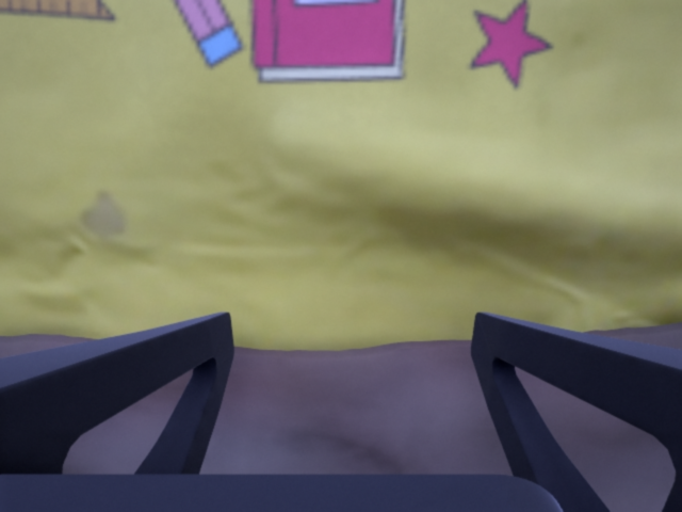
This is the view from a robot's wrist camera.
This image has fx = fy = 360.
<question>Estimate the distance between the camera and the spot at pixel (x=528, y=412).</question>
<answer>84 millimetres.</answer>
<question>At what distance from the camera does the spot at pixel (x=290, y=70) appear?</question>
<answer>125 millimetres.</answer>
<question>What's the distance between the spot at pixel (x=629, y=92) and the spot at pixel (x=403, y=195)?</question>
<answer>91 millimetres.</answer>
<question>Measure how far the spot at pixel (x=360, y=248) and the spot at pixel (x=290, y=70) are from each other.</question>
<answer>67 millimetres.</answer>
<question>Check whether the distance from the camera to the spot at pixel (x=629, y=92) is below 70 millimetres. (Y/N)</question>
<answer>N.</answer>
